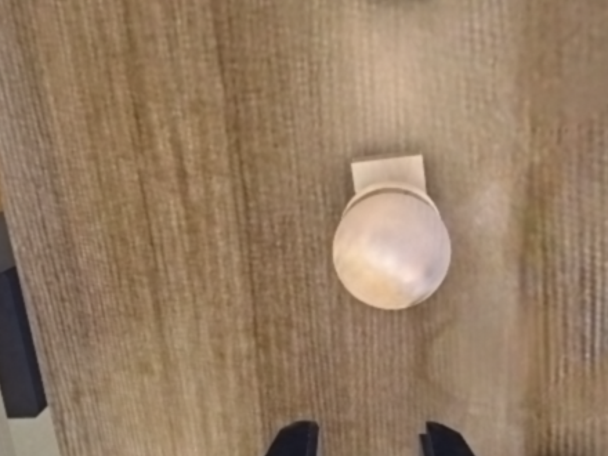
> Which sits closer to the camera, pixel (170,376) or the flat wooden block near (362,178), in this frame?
flat wooden block near (362,178)
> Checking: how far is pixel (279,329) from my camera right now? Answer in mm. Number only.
264
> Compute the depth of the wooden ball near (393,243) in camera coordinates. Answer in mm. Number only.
178
